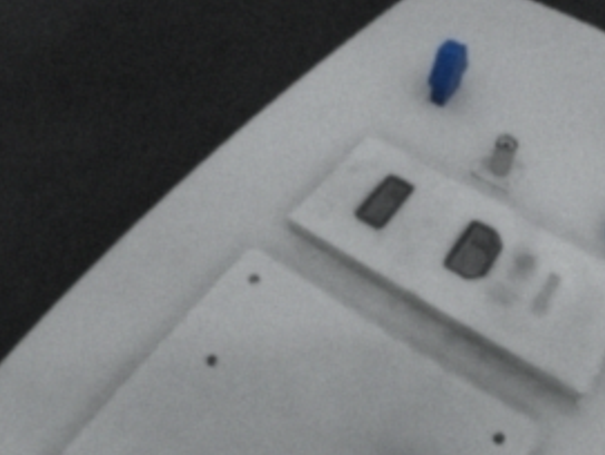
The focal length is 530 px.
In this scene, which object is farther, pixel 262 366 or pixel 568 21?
pixel 568 21

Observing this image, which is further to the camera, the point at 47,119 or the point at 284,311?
the point at 47,119

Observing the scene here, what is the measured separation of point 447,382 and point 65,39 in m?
0.294

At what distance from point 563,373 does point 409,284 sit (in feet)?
0.185

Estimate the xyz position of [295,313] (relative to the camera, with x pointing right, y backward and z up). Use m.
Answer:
(-0.002, -0.162, -0.027)

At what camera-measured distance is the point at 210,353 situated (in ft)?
0.515

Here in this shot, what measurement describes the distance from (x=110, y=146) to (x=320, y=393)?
0.155 metres

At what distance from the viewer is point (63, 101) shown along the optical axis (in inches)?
10.19

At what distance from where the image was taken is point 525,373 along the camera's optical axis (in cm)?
15.1

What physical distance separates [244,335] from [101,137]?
0.135 metres

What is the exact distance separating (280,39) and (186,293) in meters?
0.155

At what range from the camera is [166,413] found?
0.147m

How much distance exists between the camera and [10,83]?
276 mm

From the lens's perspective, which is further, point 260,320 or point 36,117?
point 36,117

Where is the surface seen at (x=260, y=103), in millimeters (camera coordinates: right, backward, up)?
(-20, -241, 57)

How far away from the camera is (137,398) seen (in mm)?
150

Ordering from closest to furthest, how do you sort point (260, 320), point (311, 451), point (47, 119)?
1. point (311, 451)
2. point (260, 320)
3. point (47, 119)

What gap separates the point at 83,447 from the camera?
14.2 centimetres

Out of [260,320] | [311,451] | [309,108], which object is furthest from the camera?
[309,108]

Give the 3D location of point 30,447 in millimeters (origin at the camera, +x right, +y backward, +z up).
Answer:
(-93, -151, -73)

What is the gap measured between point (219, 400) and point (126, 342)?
0.144 feet

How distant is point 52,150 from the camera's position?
0.780 feet

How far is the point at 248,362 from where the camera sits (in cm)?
15.4
